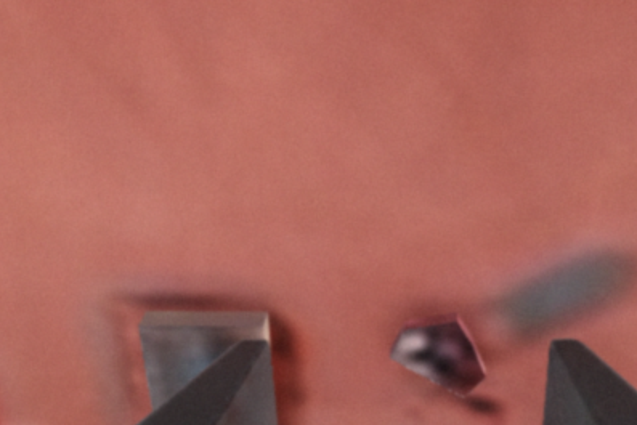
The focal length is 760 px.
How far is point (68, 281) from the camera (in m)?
0.089
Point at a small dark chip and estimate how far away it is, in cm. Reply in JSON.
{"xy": [426, 340], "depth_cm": 8.9}
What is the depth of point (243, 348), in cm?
7.2
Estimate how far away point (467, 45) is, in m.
0.077
